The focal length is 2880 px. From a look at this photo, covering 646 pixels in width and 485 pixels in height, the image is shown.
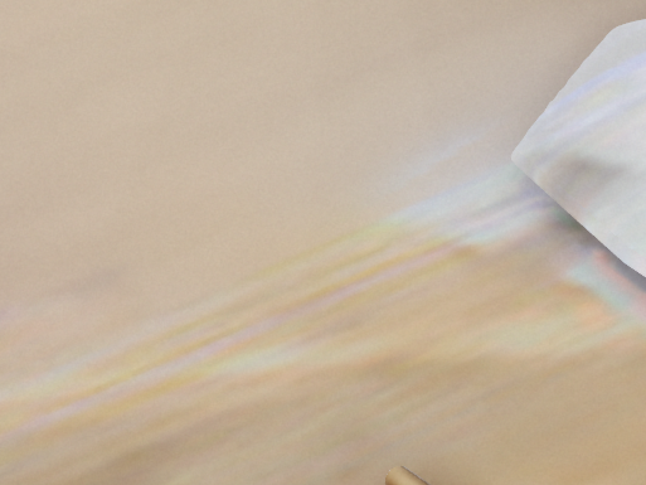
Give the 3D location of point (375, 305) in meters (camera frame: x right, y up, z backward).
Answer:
(0.007, -0.008, -0.385)

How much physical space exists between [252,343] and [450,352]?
2.7cm

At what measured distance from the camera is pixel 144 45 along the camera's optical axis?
46.1cm

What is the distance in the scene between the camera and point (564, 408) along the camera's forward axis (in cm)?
35.8

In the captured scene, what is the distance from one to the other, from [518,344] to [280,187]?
2.29 inches

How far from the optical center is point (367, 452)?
1.170 ft

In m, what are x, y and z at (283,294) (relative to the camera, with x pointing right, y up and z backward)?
(-0.005, -0.007, -0.391)

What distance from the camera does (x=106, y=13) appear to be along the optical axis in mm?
473

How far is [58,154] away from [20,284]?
3.6cm

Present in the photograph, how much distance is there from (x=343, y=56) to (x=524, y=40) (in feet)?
0.093

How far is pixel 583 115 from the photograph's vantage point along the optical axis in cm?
39.5

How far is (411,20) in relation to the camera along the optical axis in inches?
17.83

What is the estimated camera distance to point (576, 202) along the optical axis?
0.381m

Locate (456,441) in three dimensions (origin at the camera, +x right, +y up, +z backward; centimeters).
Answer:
(1.6, -2.5, -35.6)

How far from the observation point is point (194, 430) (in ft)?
1.204

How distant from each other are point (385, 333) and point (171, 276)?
37 mm

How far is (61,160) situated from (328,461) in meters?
0.095

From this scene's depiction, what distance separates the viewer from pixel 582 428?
0.353m
